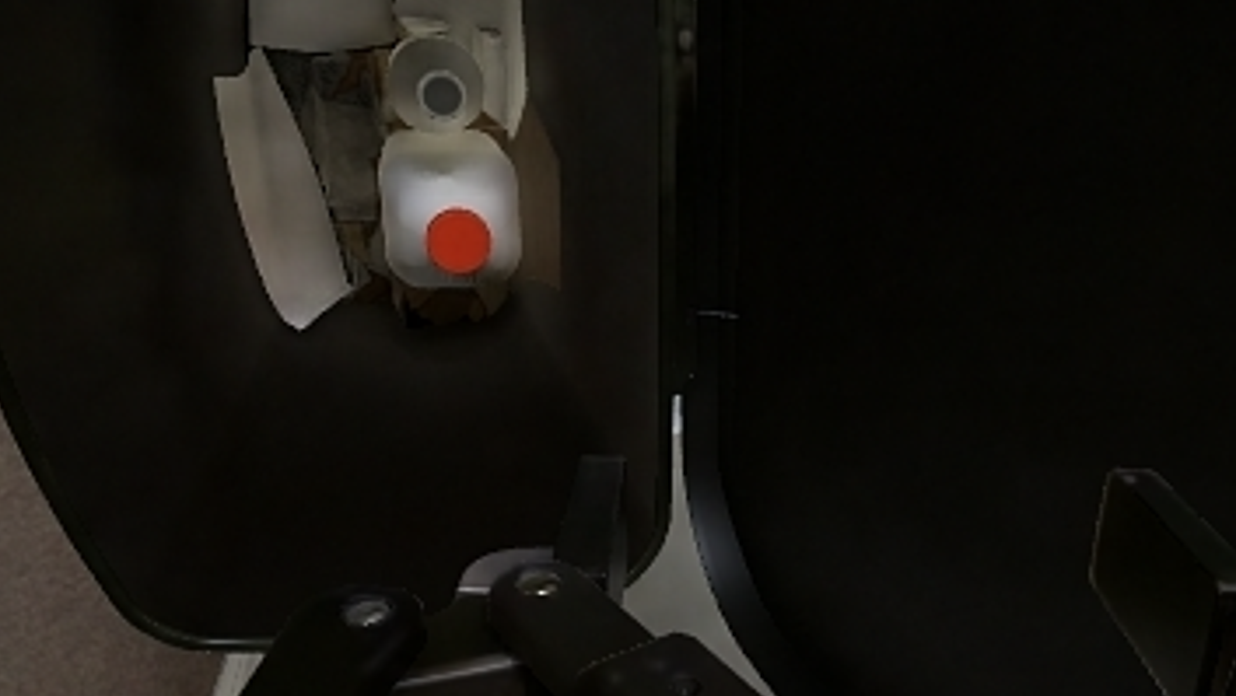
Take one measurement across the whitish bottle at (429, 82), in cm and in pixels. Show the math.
Real size ≈ 6.6 cm
Edges: (389, 62), (480, 108)
Size in pixels = √((480 - 389)² + (108 - 62)²) = 102 px
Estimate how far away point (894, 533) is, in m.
0.37
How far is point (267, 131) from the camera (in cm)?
78.5
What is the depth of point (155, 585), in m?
0.43
